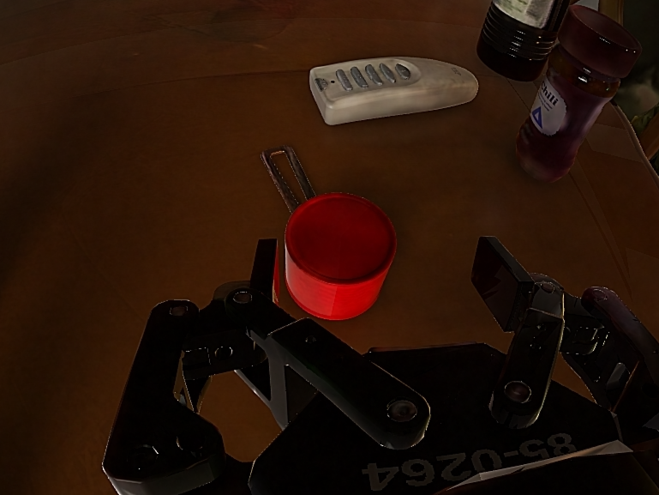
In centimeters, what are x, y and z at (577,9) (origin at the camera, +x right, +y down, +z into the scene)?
(14.5, -13.7, 18.2)

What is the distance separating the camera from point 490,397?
83 millimetres

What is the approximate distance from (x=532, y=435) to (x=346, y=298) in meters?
0.113

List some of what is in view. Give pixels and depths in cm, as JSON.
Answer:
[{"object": "red round container", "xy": [346, 268], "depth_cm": 17.2}, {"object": "small dark jar", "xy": [542, 153], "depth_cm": 24.4}, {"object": "white remote control", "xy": [350, 79], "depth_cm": 27.1}]

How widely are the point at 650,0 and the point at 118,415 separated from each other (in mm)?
2030

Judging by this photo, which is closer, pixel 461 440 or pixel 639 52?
pixel 461 440

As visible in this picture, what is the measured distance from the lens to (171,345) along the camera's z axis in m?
0.094

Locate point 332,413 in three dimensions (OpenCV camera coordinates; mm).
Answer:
(1, 34, 81)

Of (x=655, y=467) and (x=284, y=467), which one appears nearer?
(x=655, y=467)

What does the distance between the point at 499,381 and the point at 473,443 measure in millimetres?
16

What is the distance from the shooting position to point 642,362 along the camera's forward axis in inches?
3.42

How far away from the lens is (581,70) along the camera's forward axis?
186 millimetres

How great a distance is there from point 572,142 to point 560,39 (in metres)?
0.068

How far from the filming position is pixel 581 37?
0.567 feet

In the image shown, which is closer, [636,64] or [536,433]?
[536,433]

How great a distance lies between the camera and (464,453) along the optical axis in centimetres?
6.9

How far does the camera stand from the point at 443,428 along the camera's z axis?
77mm

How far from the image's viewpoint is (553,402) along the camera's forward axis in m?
0.081
